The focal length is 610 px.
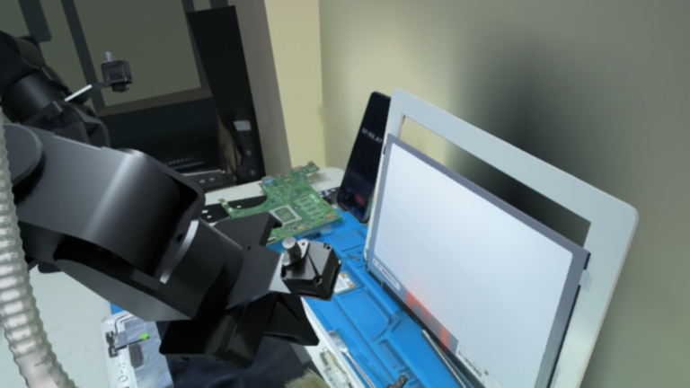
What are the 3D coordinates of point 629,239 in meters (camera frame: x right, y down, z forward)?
(0.174, 0.028, 0.373)

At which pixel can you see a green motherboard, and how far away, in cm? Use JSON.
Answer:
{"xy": [292, 204], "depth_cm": 79.0}

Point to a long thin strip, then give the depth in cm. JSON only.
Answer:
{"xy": [446, 361], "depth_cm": 53.3}

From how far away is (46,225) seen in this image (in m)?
0.324

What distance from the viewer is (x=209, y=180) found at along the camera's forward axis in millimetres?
1552

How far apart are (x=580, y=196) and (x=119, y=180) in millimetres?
291

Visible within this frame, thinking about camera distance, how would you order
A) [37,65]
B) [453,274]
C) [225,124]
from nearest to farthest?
[453,274]
[37,65]
[225,124]

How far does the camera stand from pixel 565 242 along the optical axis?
0.414 m

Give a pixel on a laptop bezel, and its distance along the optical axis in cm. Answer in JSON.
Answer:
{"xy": [580, 336], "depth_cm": 40.9}

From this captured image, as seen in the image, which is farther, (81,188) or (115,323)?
(115,323)

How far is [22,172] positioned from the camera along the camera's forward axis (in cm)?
32.6

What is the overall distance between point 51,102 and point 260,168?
969mm

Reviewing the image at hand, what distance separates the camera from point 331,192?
834 millimetres

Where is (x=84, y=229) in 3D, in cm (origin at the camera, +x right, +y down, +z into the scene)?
(-13.8, 1.9, 32.5)

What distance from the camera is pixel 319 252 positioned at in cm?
33.9

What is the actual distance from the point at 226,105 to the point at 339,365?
3.501 feet

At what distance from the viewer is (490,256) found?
485mm

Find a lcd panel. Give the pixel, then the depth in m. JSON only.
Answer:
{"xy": [453, 260], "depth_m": 0.529}

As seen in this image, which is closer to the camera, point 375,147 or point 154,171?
point 154,171

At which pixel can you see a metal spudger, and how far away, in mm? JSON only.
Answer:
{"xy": [336, 338], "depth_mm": 577}

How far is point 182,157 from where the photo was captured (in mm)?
1586

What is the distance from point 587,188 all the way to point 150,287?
0.280 meters

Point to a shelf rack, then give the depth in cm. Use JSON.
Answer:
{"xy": [210, 41], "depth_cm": 142.8}
